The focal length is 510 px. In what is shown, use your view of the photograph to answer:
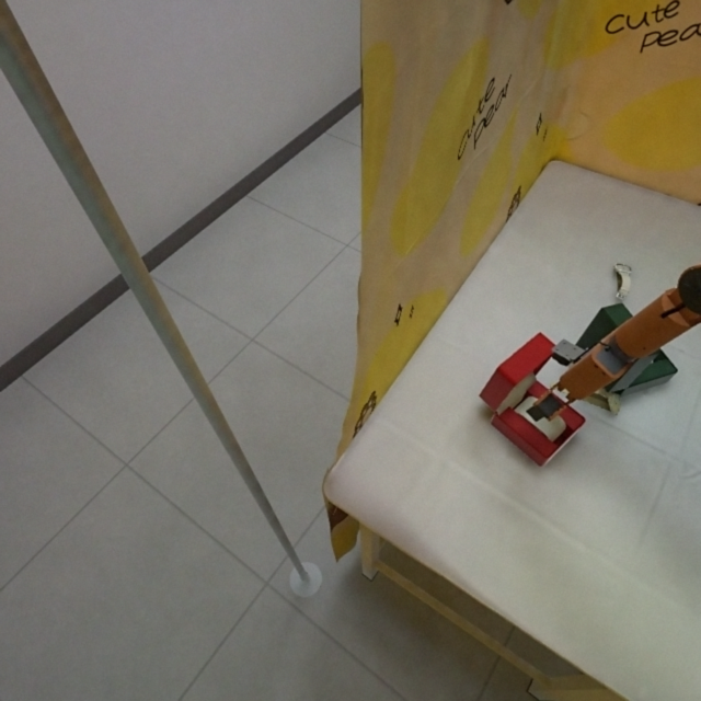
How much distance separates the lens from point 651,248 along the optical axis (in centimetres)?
106.9

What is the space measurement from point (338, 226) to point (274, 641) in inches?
62.61

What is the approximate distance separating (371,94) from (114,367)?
168.6 cm

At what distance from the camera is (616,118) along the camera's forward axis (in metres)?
1.09

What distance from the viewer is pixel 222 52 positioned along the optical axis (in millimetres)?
1889

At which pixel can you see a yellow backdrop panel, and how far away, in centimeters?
[454, 176], 74.1 centimeters

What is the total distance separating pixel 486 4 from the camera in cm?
59.2

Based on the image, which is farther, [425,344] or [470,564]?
[425,344]

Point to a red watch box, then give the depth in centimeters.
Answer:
(512,425), 80.6 centimeters

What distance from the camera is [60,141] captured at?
11.31 inches

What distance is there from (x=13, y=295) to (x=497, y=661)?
1821 mm

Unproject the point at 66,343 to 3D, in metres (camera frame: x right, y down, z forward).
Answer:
(-1.071, -0.027, 1.904)

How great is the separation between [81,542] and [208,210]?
1387 millimetres

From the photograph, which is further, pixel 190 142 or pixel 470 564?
pixel 190 142

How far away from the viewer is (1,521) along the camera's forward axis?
153.0 centimetres

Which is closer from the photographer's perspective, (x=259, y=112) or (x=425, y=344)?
(x=425, y=344)

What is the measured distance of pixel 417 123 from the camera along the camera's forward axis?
0.56 meters

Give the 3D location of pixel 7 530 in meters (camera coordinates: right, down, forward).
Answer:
(-1.029, 0.540, 1.515)

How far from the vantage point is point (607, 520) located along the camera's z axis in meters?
0.76
